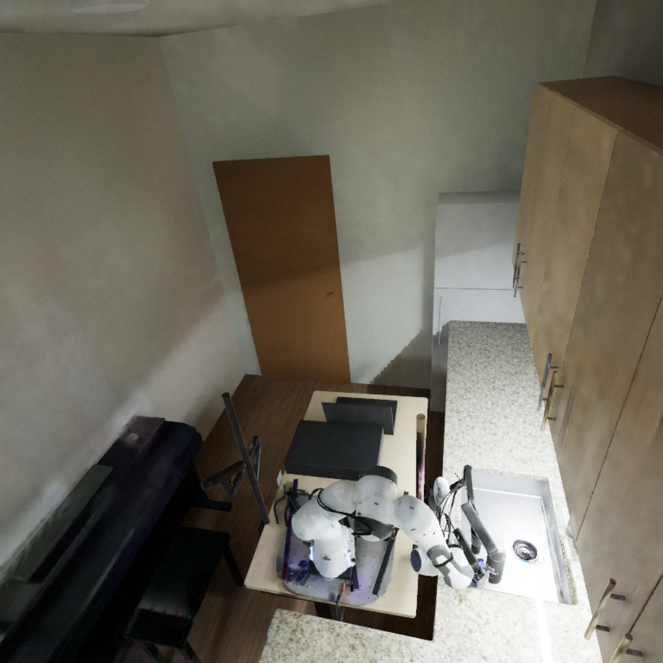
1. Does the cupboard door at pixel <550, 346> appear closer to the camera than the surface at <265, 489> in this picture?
yes
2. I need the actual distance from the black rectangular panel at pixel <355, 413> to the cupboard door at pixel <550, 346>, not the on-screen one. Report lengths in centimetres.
106cm
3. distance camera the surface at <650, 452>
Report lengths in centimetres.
73cm
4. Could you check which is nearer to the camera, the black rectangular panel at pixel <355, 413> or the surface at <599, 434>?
the surface at <599, 434>
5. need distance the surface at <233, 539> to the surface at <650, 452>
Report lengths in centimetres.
271cm
